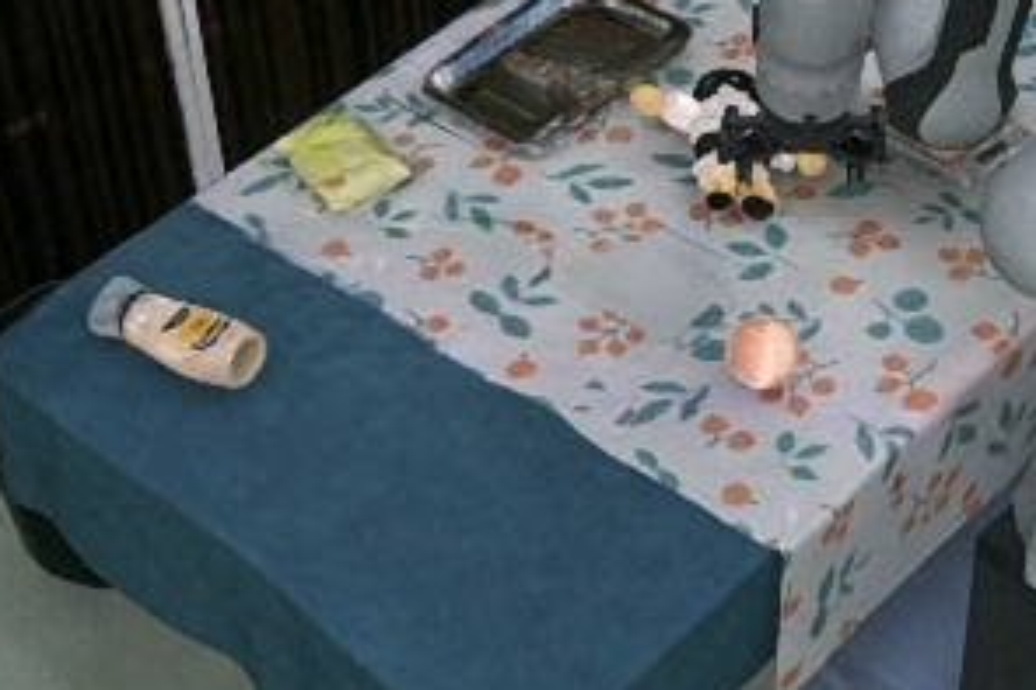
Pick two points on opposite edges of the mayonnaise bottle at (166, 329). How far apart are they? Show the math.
Physical span: about 16.1 cm
Edges: (94, 301), (259, 367)
Apparent span = sqrt((259 - 94)^2 + (367 - 301)^2) = 178 px
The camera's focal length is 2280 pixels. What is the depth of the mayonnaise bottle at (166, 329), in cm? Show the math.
Distance = focal length * physical span / apparent span = 2280 * 16.1 / 178 = 206.2 cm
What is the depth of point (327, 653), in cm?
179.9
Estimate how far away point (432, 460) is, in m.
1.92
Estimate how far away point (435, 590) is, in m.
1.81
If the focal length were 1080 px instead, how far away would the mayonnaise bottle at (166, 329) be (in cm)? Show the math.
Distance = focal length * physical span / apparent span = 1080 * 16.1 / 178 = 97.7 cm
